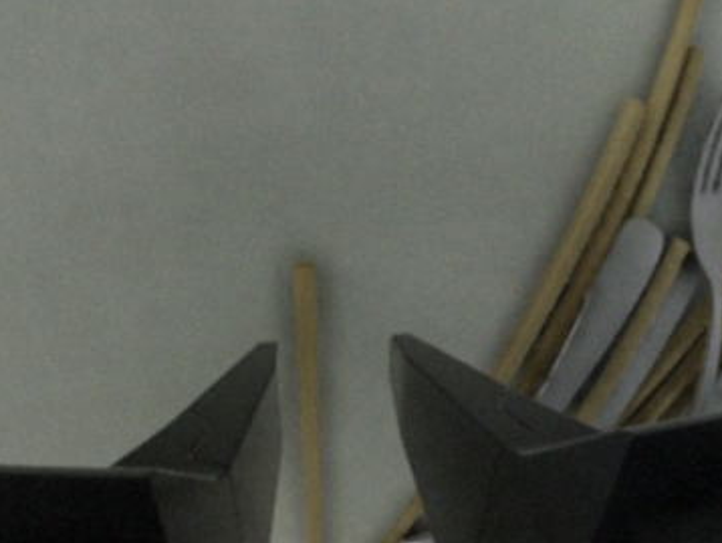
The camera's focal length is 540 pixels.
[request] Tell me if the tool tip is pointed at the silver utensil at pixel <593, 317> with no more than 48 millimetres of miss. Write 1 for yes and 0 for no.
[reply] 0
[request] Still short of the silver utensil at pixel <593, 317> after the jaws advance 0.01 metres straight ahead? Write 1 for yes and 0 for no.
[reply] 1
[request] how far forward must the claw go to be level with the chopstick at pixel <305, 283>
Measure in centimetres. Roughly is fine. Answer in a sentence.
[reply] The chopstick at pixel <305, 283> lies ahead of the gripper tips, along the gripper axis, by 3 centimetres.
